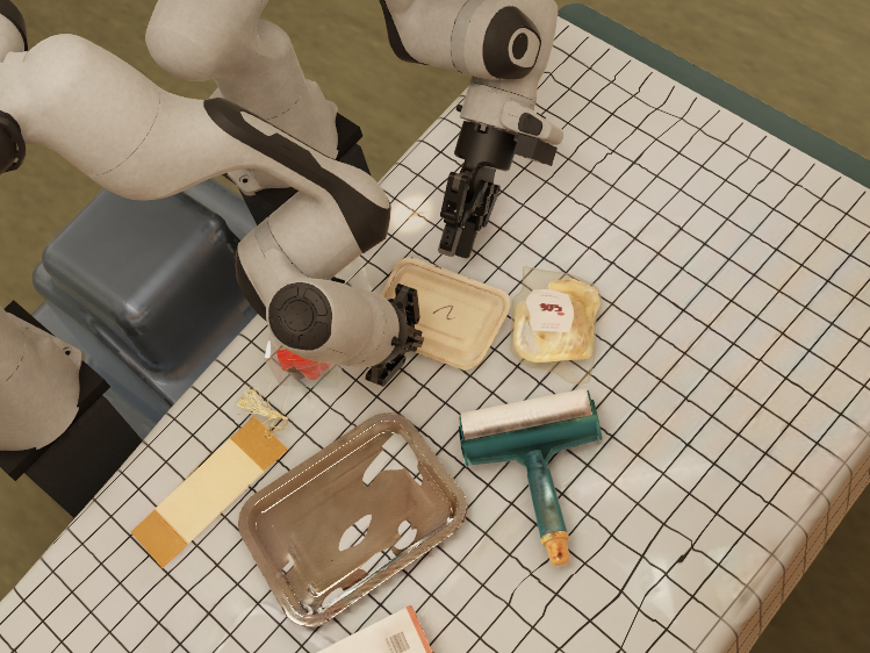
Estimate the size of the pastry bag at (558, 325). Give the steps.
True size: about 10.7 cm
Opposite edges: (511, 318), (595, 332)
Apparent size = sqrt((595 - 511)^2 + (332 - 318)^2) = 85 px
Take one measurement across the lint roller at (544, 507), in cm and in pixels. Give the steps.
True size: about 20.0 cm
Opposite edges: (523, 400), (556, 567)
Apparent size = sqrt((556 - 523)^2 + (567 - 400)^2) = 170 px
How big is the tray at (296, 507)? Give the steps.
True size: about 25.0 cm
Opposite edges: (263, 576), (438, 459)
Apparent size = sqrt((438 - 263)^2 + (576 - 459)^2) = 211 px
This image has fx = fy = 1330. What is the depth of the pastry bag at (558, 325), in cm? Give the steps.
Distance = focal length * true size / apparent size = 1330 * 10.7 / 85 = 167.4 cm
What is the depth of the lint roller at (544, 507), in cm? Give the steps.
Distance = focal length * true size / apparent size = 1330 * 20.0 / 170 = 156.5 cm
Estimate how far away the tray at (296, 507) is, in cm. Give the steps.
Distance = focal length * true size / apparent size = 1330 * 25.0 / 211 = 157.6 cm
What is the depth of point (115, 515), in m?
1.660
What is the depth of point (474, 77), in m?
1.673
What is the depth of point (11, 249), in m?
2.850
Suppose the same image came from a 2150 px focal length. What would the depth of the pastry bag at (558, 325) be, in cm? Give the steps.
Distance = focal length * true size / apparent size = 2150 * 10.7 / 85 = 270.6 cm
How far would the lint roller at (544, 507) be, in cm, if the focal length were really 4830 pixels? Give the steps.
Distance = focal length * true size / apparent size = 4830 * 20.0 / 170 = 568.2 cm
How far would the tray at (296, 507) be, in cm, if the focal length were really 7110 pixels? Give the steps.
Distance = focal length * true size / apparent size = 7110 * 25.0 / 211 = 842.4 cm
